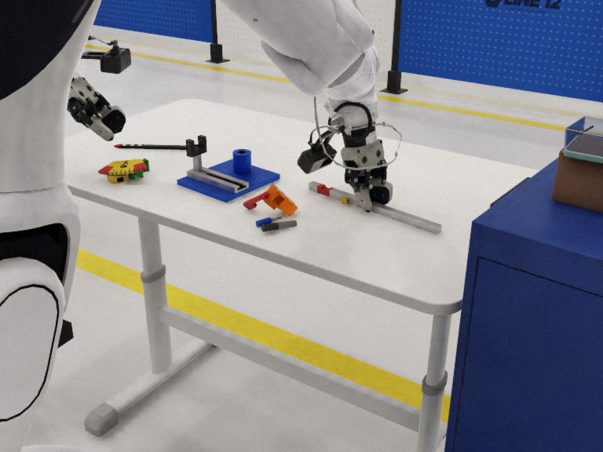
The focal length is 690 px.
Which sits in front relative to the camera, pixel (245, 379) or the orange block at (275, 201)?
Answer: orange block at (275, 201)
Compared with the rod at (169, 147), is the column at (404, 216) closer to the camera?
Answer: yes
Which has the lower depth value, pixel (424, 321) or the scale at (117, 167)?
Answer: scale at (117, 167)
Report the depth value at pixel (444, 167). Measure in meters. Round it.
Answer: 1.4
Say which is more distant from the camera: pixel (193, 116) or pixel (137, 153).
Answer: pixel (193, 116)
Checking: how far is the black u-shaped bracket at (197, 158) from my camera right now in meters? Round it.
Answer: 1.3
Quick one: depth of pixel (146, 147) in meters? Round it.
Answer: 1.5
